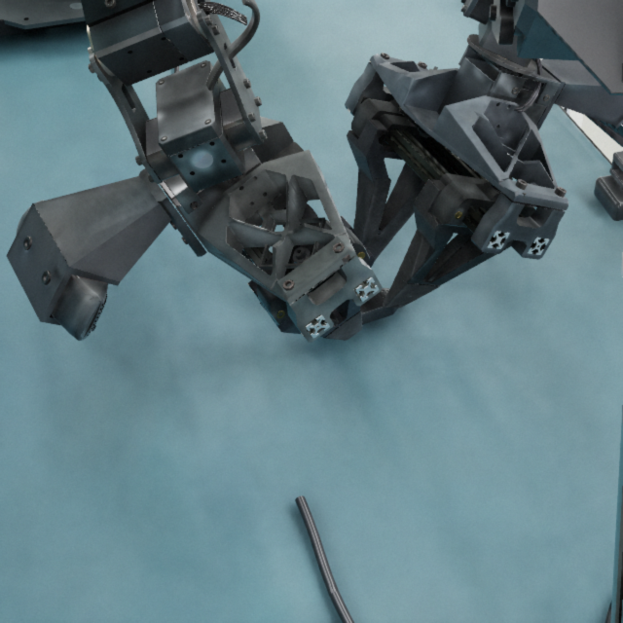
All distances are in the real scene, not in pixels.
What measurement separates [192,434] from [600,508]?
0.215 m

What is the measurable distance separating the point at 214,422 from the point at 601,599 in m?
0.220

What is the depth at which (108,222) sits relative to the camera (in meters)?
0.591

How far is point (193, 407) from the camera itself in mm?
683

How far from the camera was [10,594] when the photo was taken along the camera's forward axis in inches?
23.18

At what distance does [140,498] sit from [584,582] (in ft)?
0.729

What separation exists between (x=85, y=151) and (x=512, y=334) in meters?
0.330

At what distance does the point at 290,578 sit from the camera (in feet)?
1.961

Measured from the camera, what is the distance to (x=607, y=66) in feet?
1.006

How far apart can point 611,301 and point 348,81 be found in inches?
11.60

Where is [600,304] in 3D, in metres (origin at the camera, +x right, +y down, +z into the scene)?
(0.173, -0.004, 0.752)

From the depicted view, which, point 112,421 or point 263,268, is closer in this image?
point 263,268

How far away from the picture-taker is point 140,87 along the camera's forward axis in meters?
0.932

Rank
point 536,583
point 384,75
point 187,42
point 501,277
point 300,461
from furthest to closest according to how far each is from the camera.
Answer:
point 501,277
point 384,75
point 300,461
point 536,583
point 187,42

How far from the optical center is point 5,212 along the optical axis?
81.3 centimetres

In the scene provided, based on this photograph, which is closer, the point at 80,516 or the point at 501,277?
the point at 80,516

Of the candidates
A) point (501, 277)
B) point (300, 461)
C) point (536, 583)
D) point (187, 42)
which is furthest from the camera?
point (501, 277)

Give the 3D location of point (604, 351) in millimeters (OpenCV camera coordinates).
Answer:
(168, 23, 721)

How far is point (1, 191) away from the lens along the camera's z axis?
83.1 centimetres

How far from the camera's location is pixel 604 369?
71.0 centimetres

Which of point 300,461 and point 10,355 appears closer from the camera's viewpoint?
point 300,461

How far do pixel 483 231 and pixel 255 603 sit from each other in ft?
0.711

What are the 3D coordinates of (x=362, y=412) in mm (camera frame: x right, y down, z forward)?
(28, 55, 682)
